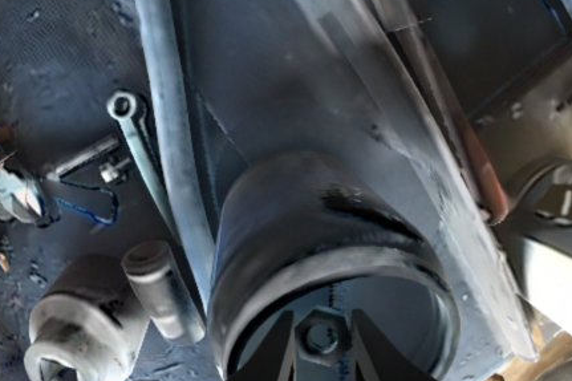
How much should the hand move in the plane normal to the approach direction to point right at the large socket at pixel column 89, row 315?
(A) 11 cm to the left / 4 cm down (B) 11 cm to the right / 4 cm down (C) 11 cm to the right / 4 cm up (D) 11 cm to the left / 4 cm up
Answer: (A) 11 cm to the left / 4 cm down
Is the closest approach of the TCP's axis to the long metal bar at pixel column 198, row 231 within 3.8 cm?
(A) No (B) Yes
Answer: (A) No
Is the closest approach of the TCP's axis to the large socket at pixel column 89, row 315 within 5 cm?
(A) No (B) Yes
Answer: (A) No
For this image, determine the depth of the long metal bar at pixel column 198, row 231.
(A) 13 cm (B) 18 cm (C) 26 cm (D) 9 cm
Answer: (B) 18 cm
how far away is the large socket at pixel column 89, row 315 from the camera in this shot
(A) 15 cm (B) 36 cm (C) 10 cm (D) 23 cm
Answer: (A) 15 cm
